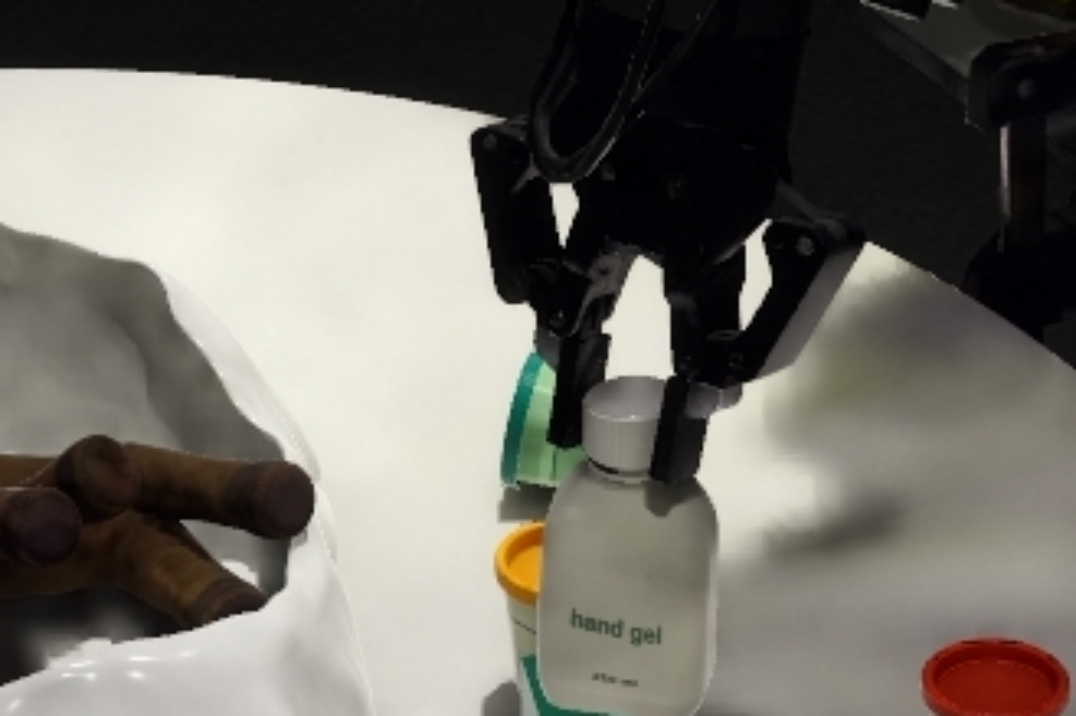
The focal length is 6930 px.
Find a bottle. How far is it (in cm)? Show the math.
Position in the image: (639, 570)
Endpoints: (539, 584), (716, 596)
Span in pixels = √((716 - 539)² + (596 - 584)²) = 177 px
Real span ≈ 5.8 cm
Distance = focal length · real span / span in pixels = 6930 · 5.8 / 177 = 227.1 cm
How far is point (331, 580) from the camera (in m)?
2.475
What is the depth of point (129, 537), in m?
2.522
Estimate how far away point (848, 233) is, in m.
2.210
